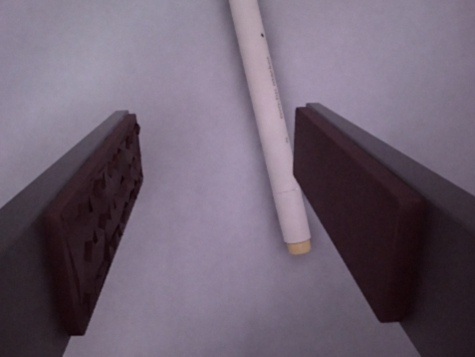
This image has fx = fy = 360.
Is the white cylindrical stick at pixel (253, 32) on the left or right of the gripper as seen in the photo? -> Right.
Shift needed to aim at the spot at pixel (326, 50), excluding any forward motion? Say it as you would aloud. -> Right by fifty-three millimetres / up by nineteen millimetres.
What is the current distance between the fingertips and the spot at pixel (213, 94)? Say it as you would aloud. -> Seventy-five millimetres.
